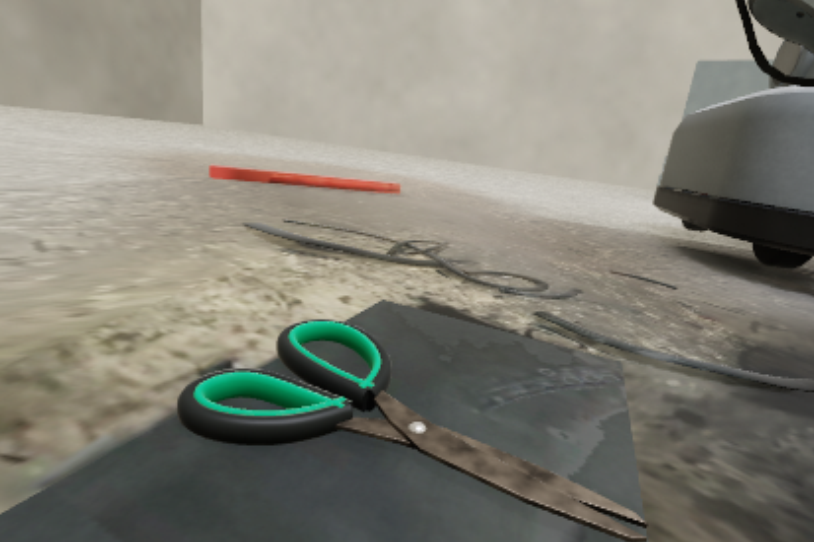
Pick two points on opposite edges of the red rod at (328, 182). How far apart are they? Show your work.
Physical size ≈ 38.9 cm
Endpoints: (208, 171), (399, 189)
Size in pixels = √((399 - 208)² + (189 - 171)²) = 192 px
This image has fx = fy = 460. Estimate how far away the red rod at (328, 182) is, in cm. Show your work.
Distance = focal length · physical size / size in pixels = 460 · 38.9 / 192 = 93.2 cm
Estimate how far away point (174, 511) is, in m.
0.141
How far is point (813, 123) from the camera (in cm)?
57.3
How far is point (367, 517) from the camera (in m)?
0.148
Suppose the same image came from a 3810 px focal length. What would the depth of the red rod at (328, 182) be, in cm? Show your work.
Distance = focal length · physical size / size in pixels = 3810 · 38.9 / 192 = 771.9 cm
